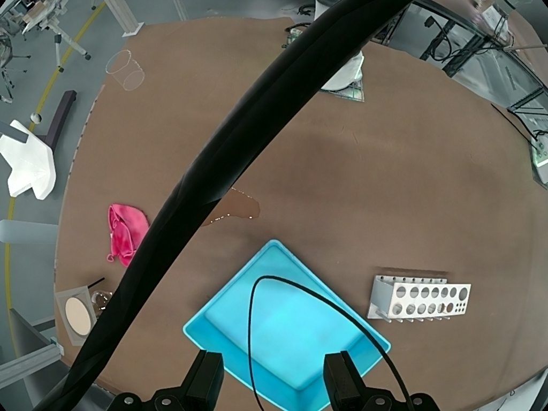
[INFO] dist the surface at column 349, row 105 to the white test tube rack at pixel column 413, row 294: 0.47 m.
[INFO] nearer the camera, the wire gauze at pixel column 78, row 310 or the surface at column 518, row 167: The wire gauze at pixel column 78, row 310.
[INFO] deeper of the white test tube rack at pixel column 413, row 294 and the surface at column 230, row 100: The surface at column 230, row 100.
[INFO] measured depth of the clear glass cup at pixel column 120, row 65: 0.47 m.
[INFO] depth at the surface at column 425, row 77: 0.53 m.
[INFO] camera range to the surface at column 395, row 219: 0.48 m.
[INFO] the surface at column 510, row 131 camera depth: 0.52 m.
